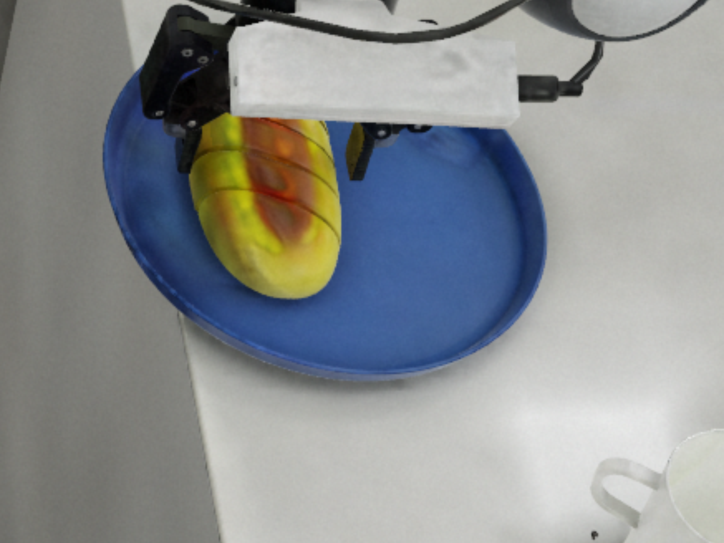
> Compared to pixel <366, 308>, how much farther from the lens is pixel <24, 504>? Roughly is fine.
40 cm
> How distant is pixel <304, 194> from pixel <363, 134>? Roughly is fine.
4 cm
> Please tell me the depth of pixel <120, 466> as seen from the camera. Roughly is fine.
130 cm
